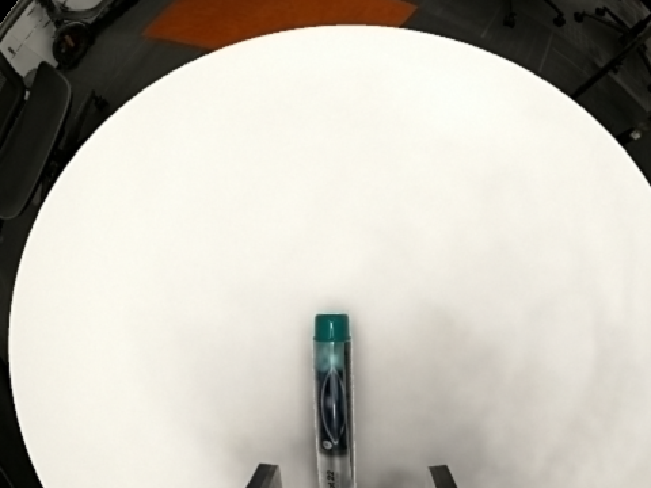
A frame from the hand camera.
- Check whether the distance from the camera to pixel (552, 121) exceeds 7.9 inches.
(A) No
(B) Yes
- (A)
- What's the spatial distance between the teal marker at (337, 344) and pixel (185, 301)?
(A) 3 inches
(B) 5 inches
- (A)
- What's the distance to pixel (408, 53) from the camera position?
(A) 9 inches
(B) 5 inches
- (B)
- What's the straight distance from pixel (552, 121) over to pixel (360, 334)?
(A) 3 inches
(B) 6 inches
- (B)
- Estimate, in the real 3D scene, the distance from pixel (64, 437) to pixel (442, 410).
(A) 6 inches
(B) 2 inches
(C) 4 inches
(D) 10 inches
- (D)
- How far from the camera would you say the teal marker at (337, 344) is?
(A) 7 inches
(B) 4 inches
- (B)
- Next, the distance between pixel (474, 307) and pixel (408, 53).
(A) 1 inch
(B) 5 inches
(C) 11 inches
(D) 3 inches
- (B)
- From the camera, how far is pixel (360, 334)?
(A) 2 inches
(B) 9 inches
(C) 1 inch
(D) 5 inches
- (D)
